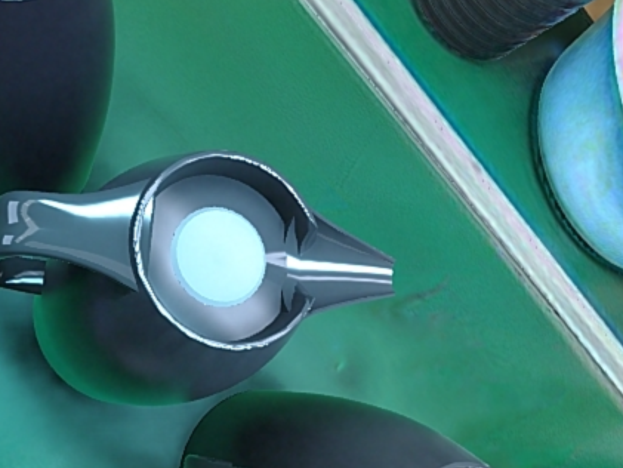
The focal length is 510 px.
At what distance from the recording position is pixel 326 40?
51.6 centimetres

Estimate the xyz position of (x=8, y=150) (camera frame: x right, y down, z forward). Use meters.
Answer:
(-0.139, -0.038, 0.219)

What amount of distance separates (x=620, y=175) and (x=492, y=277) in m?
0.143

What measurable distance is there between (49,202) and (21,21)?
0.211ft

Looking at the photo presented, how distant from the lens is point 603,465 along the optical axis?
1.862 feet

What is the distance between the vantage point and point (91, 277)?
0.602ft

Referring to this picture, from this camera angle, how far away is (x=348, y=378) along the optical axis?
1.421 feet

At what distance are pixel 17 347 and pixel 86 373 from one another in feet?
0.380

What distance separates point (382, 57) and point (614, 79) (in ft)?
0.681

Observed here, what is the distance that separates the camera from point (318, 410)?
27.1 cm

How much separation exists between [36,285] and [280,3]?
0.363 meters

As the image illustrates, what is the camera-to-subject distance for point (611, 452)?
0.580 m

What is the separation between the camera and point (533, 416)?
21.00 inches

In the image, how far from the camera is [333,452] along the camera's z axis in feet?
0.759

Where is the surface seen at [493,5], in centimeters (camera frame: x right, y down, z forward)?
(16.3, -21.0, 54.4)

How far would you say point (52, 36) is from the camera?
186 mm

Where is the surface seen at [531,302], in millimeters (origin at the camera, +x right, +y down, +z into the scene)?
(222, 75, 573)

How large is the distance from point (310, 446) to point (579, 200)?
46.2 centimetres
